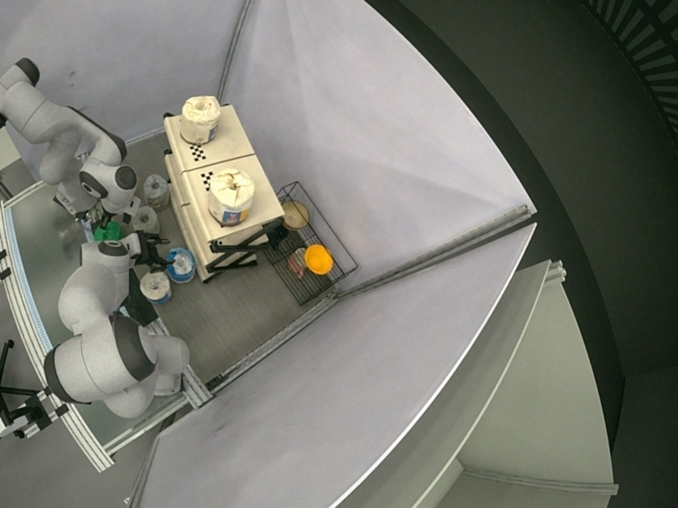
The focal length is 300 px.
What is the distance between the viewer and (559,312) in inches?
25.36

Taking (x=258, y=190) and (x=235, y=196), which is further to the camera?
(x=258, y=190)

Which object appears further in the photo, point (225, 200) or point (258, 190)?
point (258, 190)

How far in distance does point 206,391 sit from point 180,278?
44.2 centimetres

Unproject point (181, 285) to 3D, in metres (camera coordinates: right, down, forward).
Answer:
(-0.619, 0.124, 1.052)

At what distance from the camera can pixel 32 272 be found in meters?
0.734

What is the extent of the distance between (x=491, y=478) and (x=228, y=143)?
80.02 inches

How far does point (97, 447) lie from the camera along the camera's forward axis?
0.669 meters

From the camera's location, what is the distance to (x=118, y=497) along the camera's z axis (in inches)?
40.03

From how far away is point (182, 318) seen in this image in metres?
1.013

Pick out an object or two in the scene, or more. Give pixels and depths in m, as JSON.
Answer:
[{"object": "gray paper roll", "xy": [153, 184], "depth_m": 1.014}, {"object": "cream paper roll", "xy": [194, 114], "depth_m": 0.706}, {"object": "yellow-orange bowl", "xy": [317, 256], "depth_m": 1.212}]

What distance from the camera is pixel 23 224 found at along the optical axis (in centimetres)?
74.7

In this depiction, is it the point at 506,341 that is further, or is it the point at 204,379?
the point at 204,379

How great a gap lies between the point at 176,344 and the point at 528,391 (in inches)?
44.73

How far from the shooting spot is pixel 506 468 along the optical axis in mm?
1097

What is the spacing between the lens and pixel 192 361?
0.977 m

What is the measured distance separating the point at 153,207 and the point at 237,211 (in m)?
0.624

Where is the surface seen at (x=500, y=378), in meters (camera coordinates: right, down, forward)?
(0.257, 0.199, 0.395)
